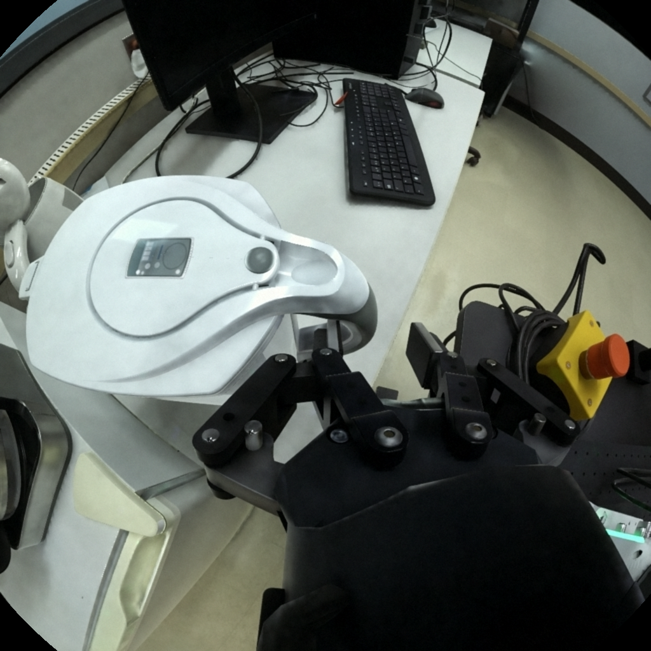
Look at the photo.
Question: Judging from the image, how far is the point at (x=82, y=339) from the point at (x=179, y=405) in cm?
Answer: 27.2 cm

Question: Which one is more in the foreground, the cable at pixel (x=238, y=82) or the computer mouse at pixel (x=434, y=99)?
Answer: The cable

Question: Estimate, in the real 3D scene, the distance from the computer mouse at pixel (x=434, y=99) to the black keyboard at pixel (x=373, y=152). (Unit: cm)
Answer: 33.4 cm

Question: Estimate how far from the lens the point at (x=82, y=339) is. (Unit: cm)
Answer: 11.2 cm

Question: How far does the camera sit from the black keyboard at pixel (x=373, y=152) in cm?
Answer: 46.5 cm

